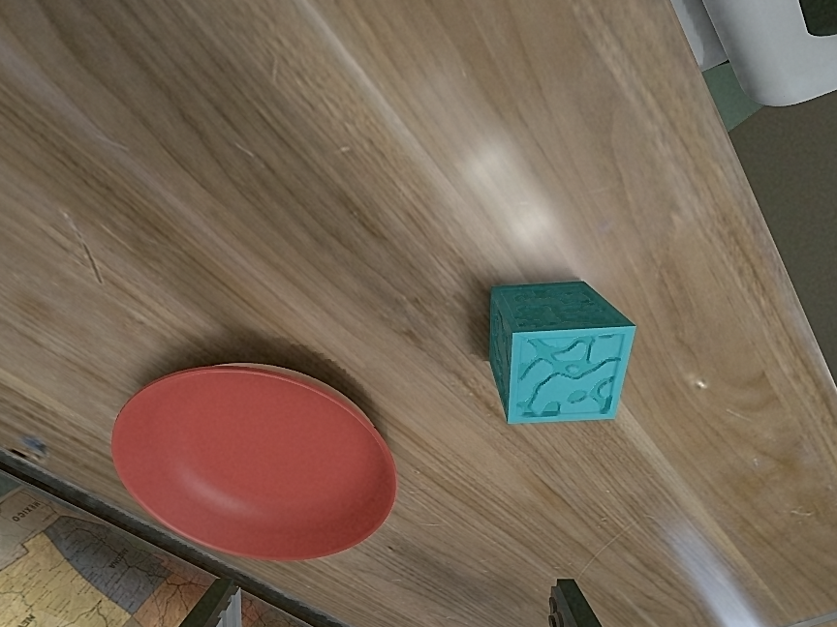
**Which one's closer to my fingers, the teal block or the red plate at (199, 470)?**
It's the teal block.

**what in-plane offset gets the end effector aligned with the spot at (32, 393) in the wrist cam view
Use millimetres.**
The move is 245 mm left and 22 mm up.

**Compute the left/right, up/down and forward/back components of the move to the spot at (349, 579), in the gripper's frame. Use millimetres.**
Using the gripper's own axes, the move from the fingertips to the spot at (349, 579) is 60 mm left, 178 mm down and 195 mm forward.

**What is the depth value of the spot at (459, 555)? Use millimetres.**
I'd estimate 294 mm.

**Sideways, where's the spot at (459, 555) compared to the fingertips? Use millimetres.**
That's 40 mm right.

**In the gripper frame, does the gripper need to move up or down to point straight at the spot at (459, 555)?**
For pointing at the spot at (459, 555), the required vertical shift in the tool frame is down.

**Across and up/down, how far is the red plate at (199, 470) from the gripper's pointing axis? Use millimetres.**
The alignment correction needed for the red plate at (199, 470) in the gripper's frame is 152 mm left and 40 mm down.

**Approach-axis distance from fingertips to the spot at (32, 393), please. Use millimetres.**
Looks like 115 mm.

